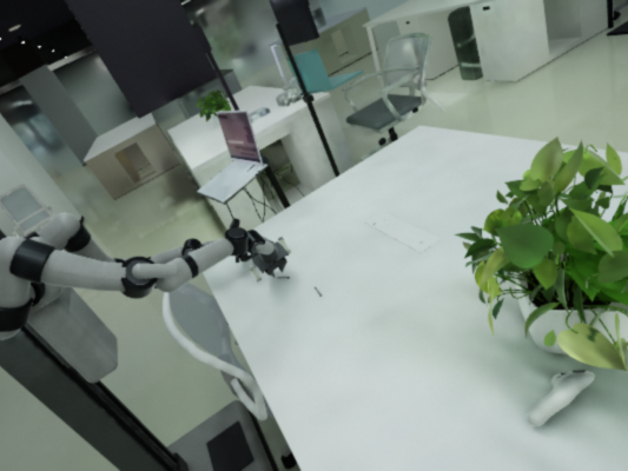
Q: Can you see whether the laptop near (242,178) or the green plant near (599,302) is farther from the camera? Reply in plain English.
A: The laptop is further.
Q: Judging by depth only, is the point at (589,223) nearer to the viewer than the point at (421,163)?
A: yes
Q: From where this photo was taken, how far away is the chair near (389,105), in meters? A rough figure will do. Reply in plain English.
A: The depth is 2.9 meters.
